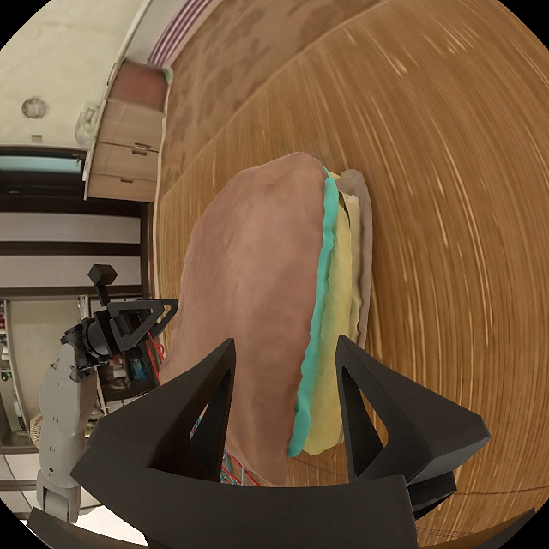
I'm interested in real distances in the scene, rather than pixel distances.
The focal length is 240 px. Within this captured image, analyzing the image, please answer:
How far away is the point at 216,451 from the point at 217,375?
0.112 feet

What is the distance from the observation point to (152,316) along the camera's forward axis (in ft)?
0.937

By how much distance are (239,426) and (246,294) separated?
0.315ft

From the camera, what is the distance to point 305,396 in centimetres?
17.5

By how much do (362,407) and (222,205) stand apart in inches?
8.49

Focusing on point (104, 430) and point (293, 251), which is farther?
point (293, 251)

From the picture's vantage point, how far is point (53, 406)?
24.9cm

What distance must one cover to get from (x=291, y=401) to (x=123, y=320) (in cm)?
25.2

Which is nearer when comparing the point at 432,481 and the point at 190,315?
the point at 432,481

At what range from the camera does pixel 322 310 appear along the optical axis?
0.650ft

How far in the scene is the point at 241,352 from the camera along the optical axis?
0.159 m

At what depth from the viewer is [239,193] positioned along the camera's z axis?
0.212 metres

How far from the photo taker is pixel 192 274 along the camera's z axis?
25.9 cm

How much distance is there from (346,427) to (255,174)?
0.645 ft

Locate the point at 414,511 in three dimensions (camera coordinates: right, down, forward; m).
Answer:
(0.048, 0.081, 0.045)

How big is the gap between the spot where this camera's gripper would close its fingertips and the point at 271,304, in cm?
4.9

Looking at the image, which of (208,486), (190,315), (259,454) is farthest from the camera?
(190,315)

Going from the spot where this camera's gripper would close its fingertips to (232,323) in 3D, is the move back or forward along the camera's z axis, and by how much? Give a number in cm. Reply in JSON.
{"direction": "forward", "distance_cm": 5.7}

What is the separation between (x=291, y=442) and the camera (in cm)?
15.1

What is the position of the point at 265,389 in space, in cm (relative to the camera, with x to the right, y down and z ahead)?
(-0.6, 7.4, 14.5)

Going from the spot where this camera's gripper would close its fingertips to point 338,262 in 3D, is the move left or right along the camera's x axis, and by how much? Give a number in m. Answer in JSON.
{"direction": "right", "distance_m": 0.048}

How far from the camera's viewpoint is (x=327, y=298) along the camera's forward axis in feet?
0.665

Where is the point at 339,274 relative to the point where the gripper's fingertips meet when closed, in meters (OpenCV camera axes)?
(0.049, -0.034, 0.087)

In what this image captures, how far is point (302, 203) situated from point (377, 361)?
11.8 cm

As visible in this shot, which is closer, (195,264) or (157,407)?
(157,407)

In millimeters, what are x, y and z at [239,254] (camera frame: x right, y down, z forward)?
(-26, -15, 184)

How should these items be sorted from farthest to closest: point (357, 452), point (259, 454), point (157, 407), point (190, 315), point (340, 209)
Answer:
point (190, 315)
point (340, 209)
point (259, 454)
point (357, 452)
point (157, 407)
